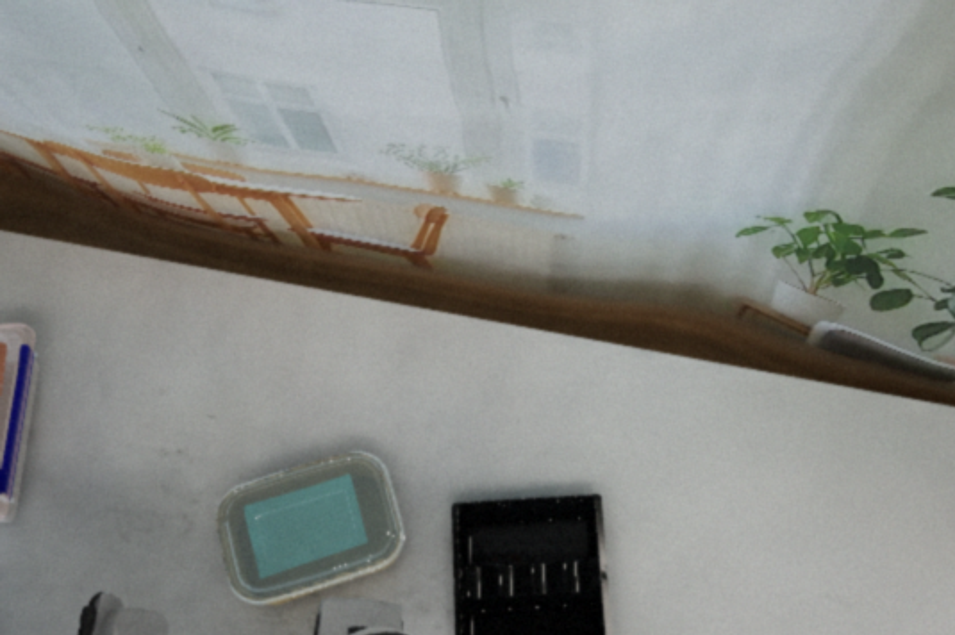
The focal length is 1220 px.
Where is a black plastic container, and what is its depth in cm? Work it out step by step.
Position in the image: (520, 569)
Edges: (453, 584), (606, 575)
Span in the image = sqrt((606 - 453)^2 + (584 - 575)^2) = 153 px
Actual span ≈ 14.5 cm
Depth = focal length * actual span / span in the image = 1220 * 14.5 / 153 = 115.6 cm
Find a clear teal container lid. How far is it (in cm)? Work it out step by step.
Position in the image: (345, 496)
Edges: (223, 552), (397, 502)
Span in the image = sqrt((397 - 223)^2 + (552 - 502)^2) = 181 px
Actual span ≈ 16.9 cm
Depth = focal length * actual span / span in the image = 1220 * 16.9 / 181 = 113.9 cm
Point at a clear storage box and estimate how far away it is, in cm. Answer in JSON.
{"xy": [9, 437], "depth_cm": 117.5}
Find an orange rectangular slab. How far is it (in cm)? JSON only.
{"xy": [15, 341], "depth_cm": 121.2}
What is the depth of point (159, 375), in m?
1.280
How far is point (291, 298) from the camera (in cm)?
131.4
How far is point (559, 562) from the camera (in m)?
1.171
